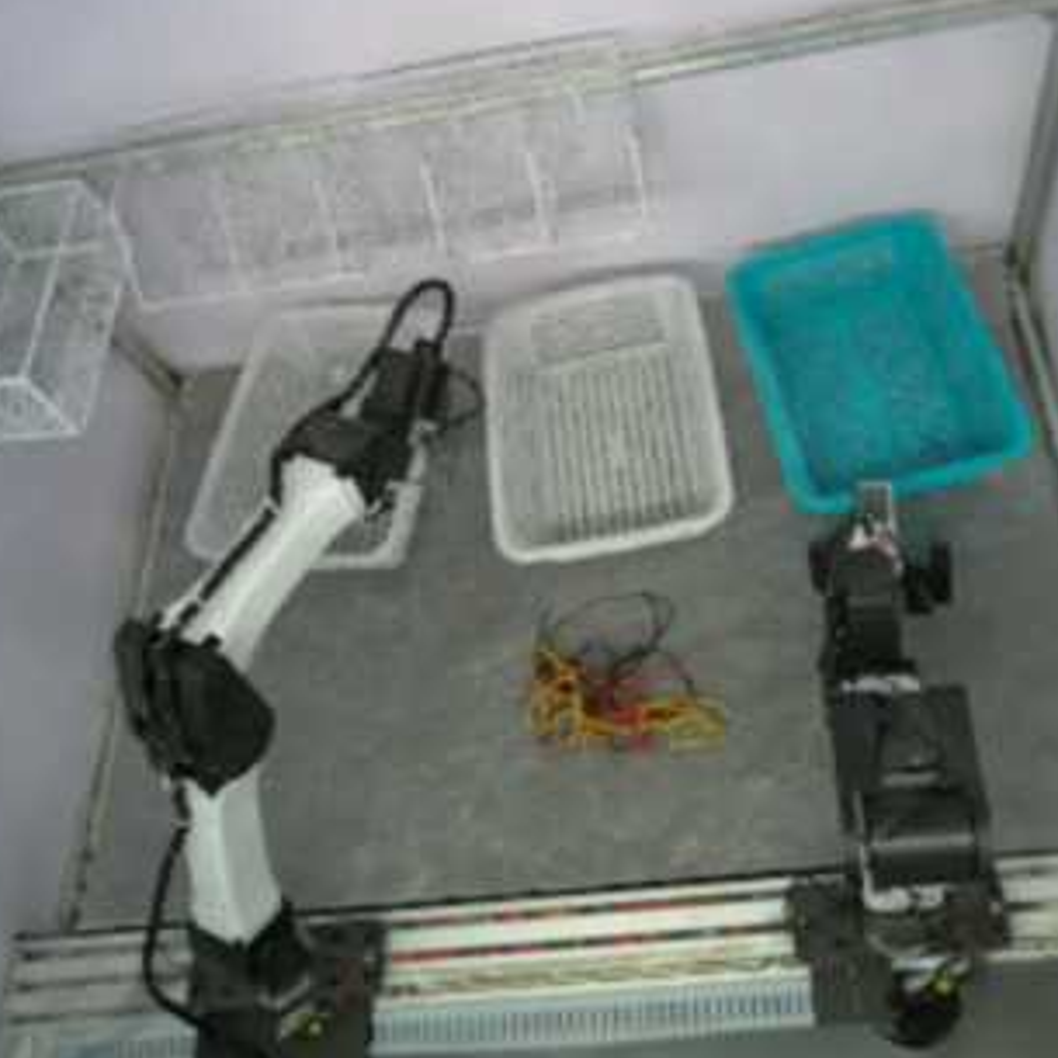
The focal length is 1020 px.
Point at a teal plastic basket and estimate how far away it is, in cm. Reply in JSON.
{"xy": [740, 282], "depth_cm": 124.4}
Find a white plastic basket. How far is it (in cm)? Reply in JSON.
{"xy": [515, 331], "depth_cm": 128.1}
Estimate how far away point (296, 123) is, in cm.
106.2
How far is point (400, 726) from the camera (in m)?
1.143
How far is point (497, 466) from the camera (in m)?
1.159
